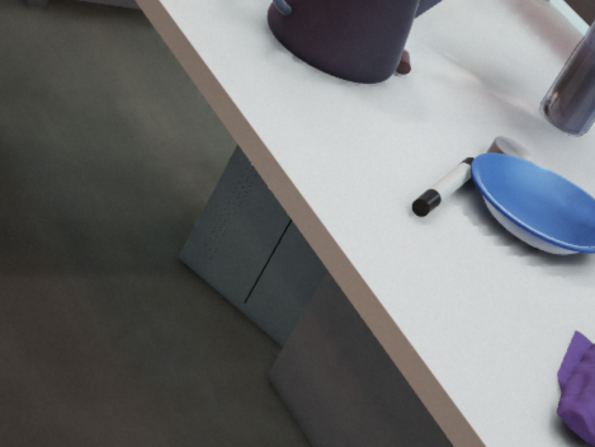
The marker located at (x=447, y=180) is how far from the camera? about 1.4 m
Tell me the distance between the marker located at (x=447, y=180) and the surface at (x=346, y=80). about 0.2 m
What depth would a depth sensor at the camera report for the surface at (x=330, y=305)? about 2.2 m
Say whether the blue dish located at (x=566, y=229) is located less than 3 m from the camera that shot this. yes
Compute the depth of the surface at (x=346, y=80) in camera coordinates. about 1.5 m
